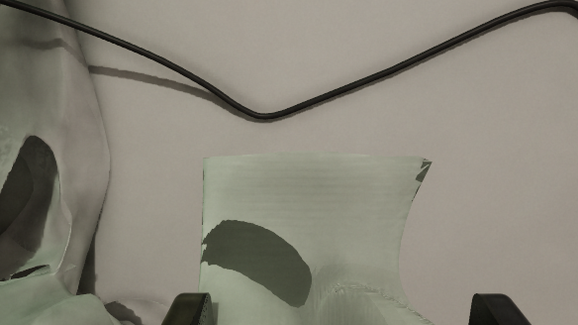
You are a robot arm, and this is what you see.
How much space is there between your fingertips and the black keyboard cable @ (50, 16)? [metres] 0.198 m
